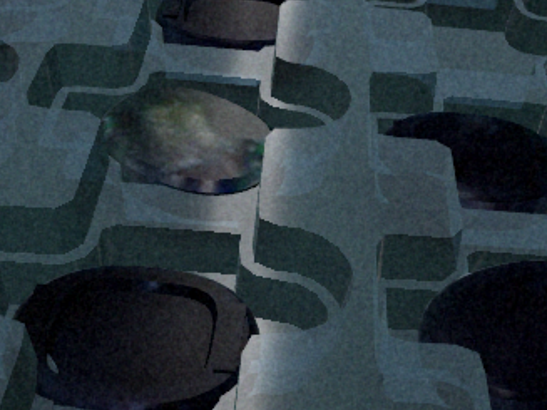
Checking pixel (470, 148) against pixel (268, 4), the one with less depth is pixel (470, 148).
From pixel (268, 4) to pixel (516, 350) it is 0.096 meters.
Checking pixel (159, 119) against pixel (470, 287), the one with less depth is pixel (470, 287).
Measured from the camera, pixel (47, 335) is 0.107 meters away.
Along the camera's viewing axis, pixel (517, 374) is 0.107 meters out.
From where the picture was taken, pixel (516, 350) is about 0.110 meters away.
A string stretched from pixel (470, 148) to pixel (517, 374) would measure 0.048 meters.
